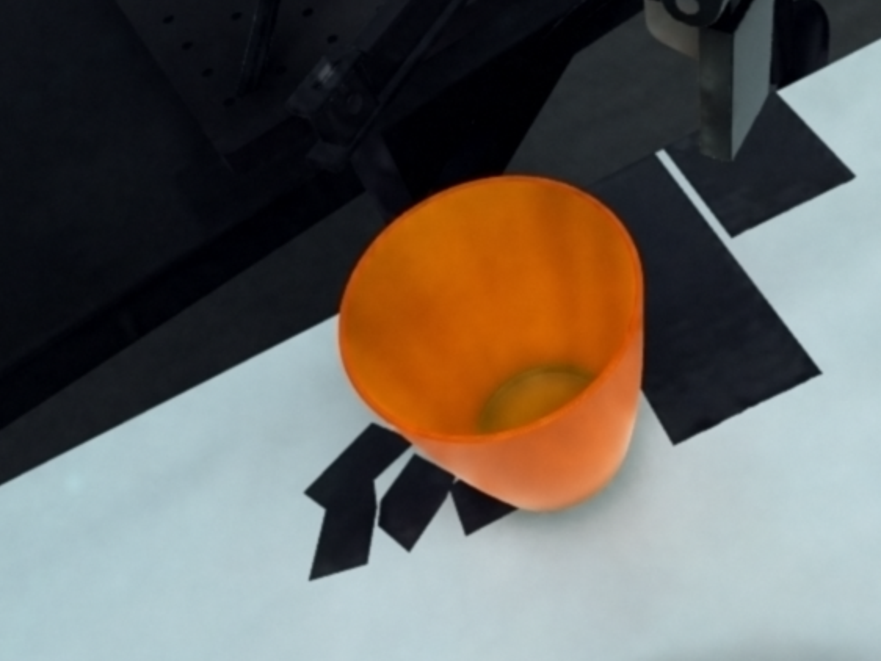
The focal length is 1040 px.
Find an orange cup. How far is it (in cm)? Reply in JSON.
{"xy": [474, 295], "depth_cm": 30.9}
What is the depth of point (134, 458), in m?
0.353
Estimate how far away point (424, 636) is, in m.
0.291
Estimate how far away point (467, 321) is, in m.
0.313
